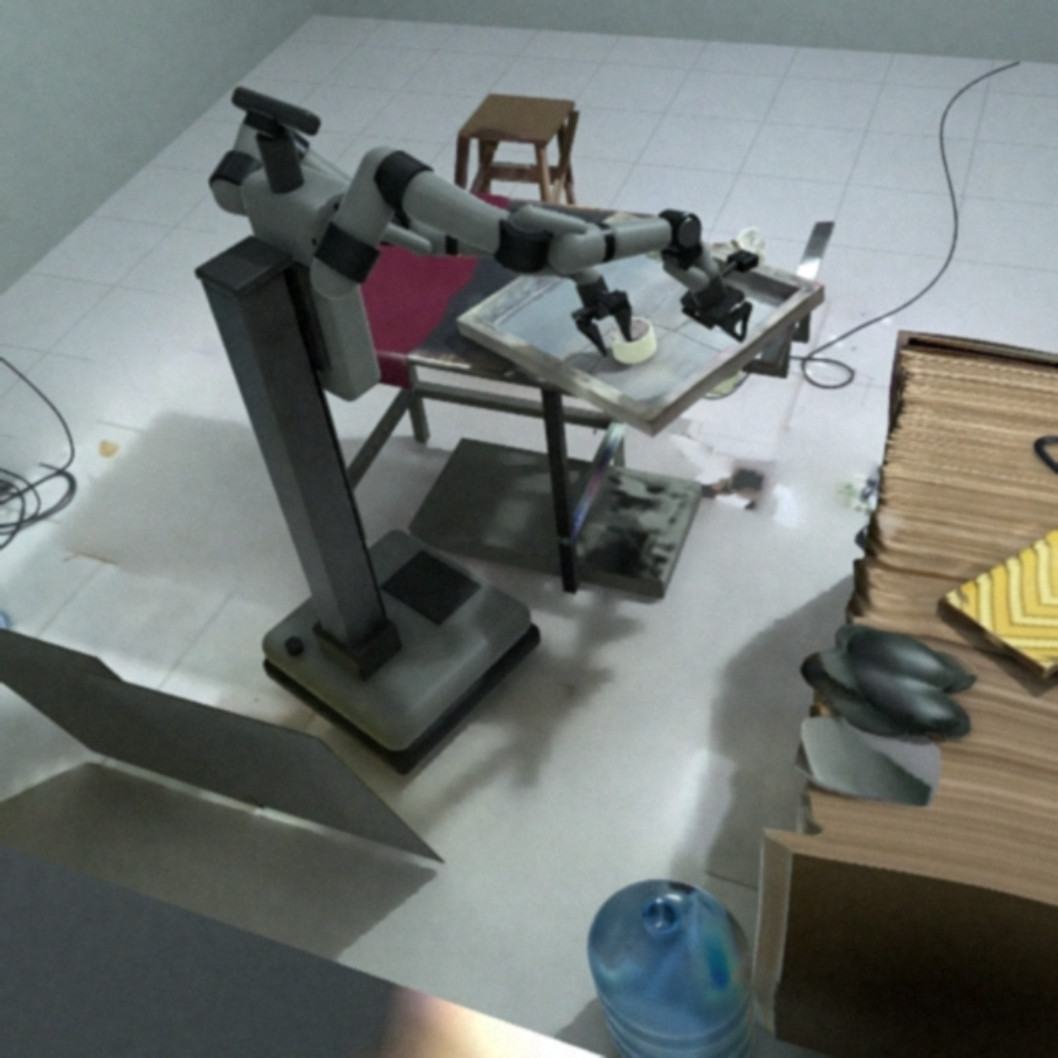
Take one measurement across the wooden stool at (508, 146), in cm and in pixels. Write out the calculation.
True size ≈ 32.8 cm
Opposite edges: (456, 142), (570, 152)
Size in the image = √((570 − 456)² + (152 − 142)²) = 114 px
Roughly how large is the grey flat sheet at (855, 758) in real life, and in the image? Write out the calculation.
True size ≈ 19.0 cm
Opposite edges: (798, 745), (940, 778)
Size in the image = √((940 − 798)² + (778 − 745)²) = 146 px
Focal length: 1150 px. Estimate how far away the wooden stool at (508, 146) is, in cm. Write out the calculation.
Distance = focal length × true size ÷ size in the image = 1150 × 32.8 ÷ 114 = 330.9 cm
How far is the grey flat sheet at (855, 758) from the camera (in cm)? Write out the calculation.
Distance = focal length × true size ÷ size in the image = 1150 × 19.0 ÷ 146 = 149.7 cm
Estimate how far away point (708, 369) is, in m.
2.12
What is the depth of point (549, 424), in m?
2.55
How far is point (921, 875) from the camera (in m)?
1.46
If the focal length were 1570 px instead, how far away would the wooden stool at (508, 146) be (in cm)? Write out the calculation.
Distance = focal length × true size ÷ size in the image = 1570 × 32.8 ÷ 114 = 451.7 cm
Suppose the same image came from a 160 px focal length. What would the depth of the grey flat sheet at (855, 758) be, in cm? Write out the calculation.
Distance = focal length × true size ÷ size in the image = 160 × 19.0 ÷ 146 = 20.8 cm
